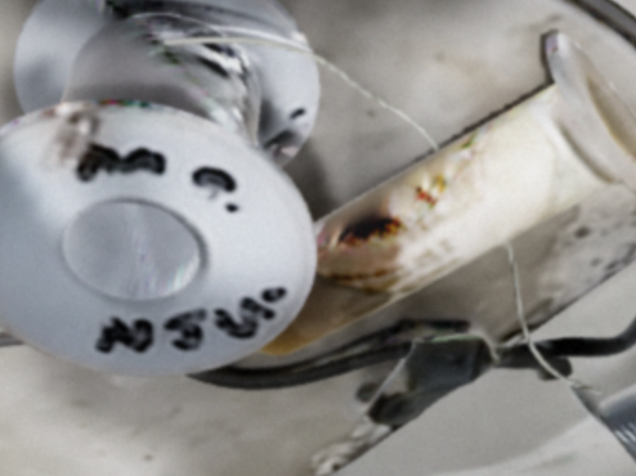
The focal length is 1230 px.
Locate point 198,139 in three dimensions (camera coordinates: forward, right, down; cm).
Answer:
(16.1, -1.6, -1.3)

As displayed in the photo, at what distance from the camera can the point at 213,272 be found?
0.18m

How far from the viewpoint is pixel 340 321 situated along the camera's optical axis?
21.6 centimetres

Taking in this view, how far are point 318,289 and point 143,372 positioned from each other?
0.04m

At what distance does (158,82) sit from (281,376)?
90 mm

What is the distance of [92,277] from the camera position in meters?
0.18

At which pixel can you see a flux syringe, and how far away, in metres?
(395, 262), 0.205 metres

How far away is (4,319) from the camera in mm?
185

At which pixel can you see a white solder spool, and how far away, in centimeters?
(164,52), 18.6 centimeters

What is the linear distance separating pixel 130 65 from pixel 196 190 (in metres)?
0.03

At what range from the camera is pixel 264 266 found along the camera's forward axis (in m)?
0.18

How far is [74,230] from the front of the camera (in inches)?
7.14

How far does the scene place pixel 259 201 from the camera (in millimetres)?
169

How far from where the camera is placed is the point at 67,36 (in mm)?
197

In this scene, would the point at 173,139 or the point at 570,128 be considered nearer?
the point at 173,139

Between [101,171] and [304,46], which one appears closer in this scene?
[101,171]

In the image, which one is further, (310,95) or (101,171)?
(310,95)

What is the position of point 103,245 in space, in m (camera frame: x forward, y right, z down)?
(0.187, -0.032, 0.001)
